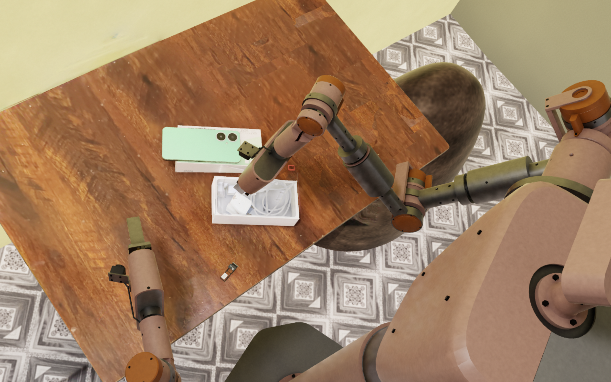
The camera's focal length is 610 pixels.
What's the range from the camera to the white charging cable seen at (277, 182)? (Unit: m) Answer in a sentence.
The camera's distance to the white charging cable seen at (277, 182) comes out to 1.336 m.

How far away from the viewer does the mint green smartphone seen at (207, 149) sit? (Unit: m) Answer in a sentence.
From the viewpoint of this photo, the mint green smartphone seen at (207, 149) is 1.324 m away.

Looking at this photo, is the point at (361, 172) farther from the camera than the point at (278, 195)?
no

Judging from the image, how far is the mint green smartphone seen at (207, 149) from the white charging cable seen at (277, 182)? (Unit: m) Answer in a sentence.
The real-world distance between the mint green smartphone seen at (207, 149) and the white charging cable seen at (277, 182) is approximately 0.167 m.

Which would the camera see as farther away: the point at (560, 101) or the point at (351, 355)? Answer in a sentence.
Between the point at (560, 101) and the point at (351, 355), the greater distance from the camera belongs to the point at (351, 355).

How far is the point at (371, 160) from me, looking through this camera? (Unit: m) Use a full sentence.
The camera's distance to the point at (371, 160) comes out to 1.085 m.

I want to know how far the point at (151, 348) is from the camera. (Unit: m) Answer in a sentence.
Along the camera's viewing axis, the point at (151, 348) is 0.995 m out.

